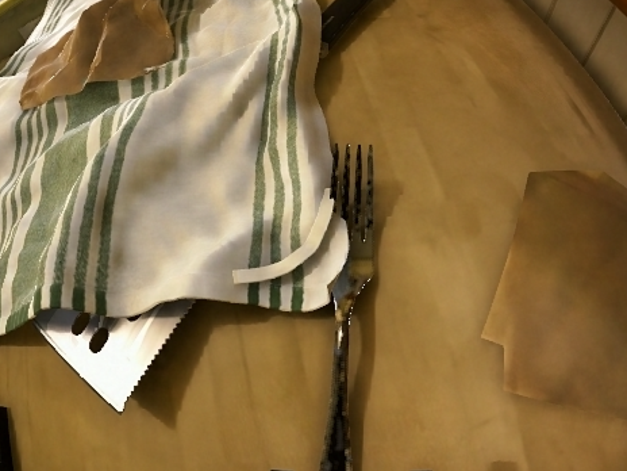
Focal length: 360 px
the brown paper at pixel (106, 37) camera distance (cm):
24.5
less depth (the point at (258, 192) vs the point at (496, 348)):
point at (496, 348)
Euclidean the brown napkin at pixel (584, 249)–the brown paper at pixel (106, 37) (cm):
39.2
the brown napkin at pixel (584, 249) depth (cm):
16.4
